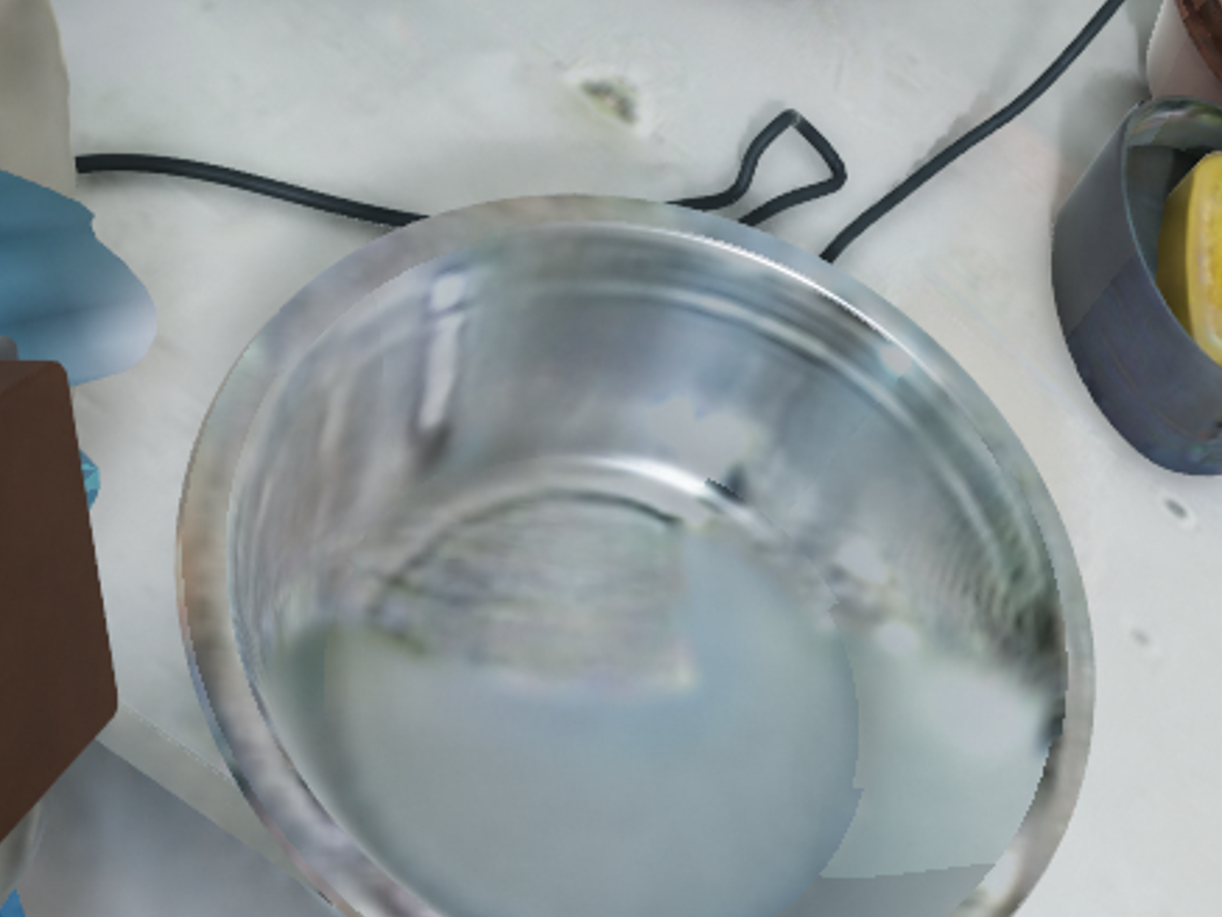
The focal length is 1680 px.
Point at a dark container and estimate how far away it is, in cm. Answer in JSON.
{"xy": [1125, 213], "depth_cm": 60.4}
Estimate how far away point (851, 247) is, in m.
0.624
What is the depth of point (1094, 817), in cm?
55.3
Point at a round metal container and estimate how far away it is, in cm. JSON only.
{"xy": [672, 742], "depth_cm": 50.5}
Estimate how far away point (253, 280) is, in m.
0.520
